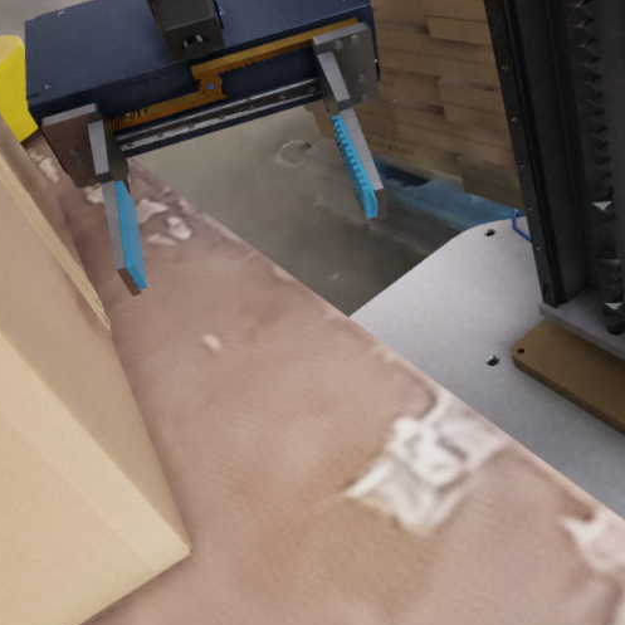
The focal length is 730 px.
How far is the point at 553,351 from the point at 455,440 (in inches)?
17.72

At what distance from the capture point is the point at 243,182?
1.972m

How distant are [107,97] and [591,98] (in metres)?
0.294

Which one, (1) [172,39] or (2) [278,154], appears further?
(2) [278,154]

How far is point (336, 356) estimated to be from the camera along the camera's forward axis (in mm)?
273

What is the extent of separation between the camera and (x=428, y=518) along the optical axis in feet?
0.692

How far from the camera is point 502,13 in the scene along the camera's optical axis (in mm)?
460

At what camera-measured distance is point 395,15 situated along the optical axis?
1230mm

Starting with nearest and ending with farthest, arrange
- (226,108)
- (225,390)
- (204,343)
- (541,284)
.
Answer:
(225,390)
(204,343)
(226,108)
(541,284)

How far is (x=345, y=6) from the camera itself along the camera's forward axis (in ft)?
1.070

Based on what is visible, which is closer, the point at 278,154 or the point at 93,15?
the point at 93,15

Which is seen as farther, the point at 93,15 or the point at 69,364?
the point at 93,15

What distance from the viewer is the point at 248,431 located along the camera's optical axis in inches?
10.25

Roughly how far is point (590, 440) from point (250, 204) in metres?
1.399

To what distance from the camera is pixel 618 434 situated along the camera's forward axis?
0.581 metres

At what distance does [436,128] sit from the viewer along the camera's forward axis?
1.309 meters

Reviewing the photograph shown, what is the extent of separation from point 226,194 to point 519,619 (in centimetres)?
183.9

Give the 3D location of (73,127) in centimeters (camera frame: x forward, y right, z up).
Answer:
(32.0, -10.4, 8.1)

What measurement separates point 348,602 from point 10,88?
476 mm

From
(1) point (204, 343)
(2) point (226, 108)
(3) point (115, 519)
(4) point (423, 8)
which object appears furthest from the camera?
(4) point (423, 8)

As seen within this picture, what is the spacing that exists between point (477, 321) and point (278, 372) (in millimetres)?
481

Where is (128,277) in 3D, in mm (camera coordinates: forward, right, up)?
(279, -70, 13)

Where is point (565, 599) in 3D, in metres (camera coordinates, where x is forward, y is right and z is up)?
(0.182, 0.063, -0.071)
